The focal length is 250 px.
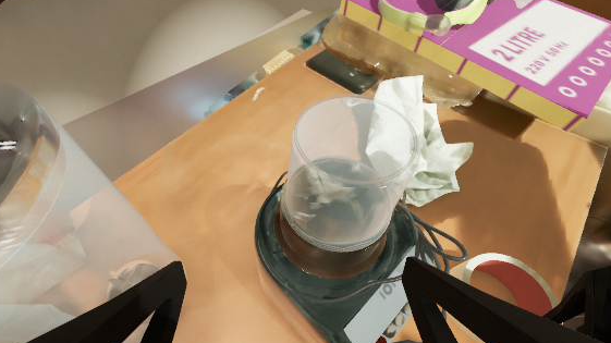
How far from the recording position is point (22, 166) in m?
0.103

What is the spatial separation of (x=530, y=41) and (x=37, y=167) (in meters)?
0.707

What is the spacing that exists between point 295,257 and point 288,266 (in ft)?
0.073

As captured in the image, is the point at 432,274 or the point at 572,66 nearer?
the point at 432,274

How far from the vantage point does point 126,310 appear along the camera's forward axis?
0.064m

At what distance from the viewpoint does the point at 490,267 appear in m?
0.324

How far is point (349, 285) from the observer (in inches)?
8.38

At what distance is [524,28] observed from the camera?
21.89 inches

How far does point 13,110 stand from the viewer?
0.127 m

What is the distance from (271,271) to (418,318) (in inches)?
5.67

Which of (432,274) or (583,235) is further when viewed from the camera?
(583,235)

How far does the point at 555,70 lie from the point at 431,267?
0.555m

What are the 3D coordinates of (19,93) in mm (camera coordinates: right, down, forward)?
(-160, -42, 129)

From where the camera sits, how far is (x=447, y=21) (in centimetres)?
45.5

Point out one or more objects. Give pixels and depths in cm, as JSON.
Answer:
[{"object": "clear blender cup", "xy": [333, 145], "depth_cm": 14.0}, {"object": "black phone", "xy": [338, 69], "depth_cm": 57.9}, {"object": "purple yellow product box", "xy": [550, 70], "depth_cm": 47.5}]

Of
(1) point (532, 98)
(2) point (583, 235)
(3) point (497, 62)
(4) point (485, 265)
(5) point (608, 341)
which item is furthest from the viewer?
(2) point (583, 235)

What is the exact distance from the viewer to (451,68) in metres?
0.492

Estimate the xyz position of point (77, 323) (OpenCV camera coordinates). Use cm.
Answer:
(-5.7, 3.9, 5.5)
